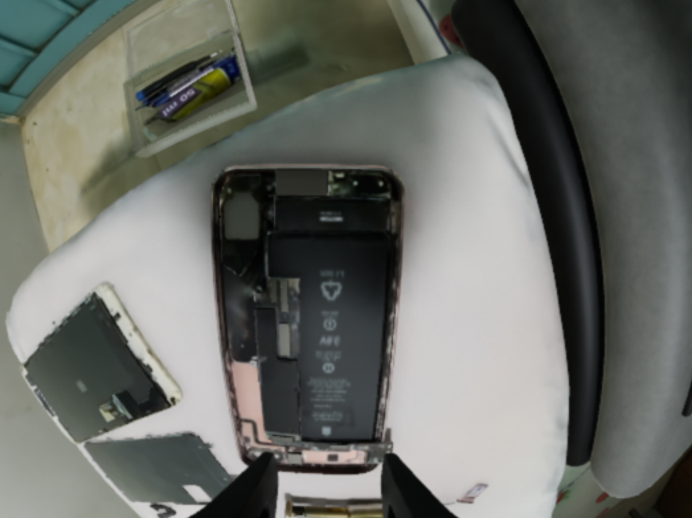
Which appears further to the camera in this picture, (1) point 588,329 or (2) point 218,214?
(1) point 588,329

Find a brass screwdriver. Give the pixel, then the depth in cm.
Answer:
(355, 509), 15.1 cm

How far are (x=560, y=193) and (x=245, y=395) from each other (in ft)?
0.743

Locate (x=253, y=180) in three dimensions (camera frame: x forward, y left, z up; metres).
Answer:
(0.117, 0.037, 0.031)

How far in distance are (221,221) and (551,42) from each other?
0.198 metres

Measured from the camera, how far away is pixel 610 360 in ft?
0.523

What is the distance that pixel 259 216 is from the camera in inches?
4.71

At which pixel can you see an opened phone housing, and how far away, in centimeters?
(346, 233), 12.2 centimeters

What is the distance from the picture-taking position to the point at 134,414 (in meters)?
0.137

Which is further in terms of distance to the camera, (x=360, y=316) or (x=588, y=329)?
(x=588, y=329)

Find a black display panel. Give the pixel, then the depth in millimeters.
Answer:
(81, 387), 135 millimeters

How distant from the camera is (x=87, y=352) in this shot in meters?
0.130

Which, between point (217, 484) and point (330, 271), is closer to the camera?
point (330, 271)

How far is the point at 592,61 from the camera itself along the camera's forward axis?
0.097 meters

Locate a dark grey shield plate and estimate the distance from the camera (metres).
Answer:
[142,475], 0.151 metres

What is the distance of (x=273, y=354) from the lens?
12.7cm

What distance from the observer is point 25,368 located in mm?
132

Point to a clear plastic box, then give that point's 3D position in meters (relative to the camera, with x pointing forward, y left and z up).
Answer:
(212, 12), at (0.302, 0.181, 0.339)

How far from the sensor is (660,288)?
0.107 meters

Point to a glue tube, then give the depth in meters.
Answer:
(204, 94), 0.314 meters

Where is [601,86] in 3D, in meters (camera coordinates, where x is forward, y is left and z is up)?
(0.101, -0.129, 0.085)

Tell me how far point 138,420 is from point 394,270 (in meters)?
0.174
